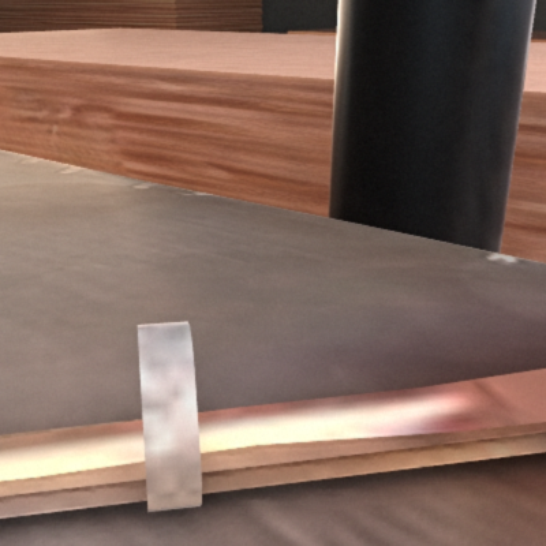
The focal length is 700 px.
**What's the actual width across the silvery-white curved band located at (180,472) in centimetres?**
1.3 cm

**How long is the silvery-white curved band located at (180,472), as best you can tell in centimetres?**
4.3 cm

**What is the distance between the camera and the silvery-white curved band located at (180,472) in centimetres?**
15.9 cm

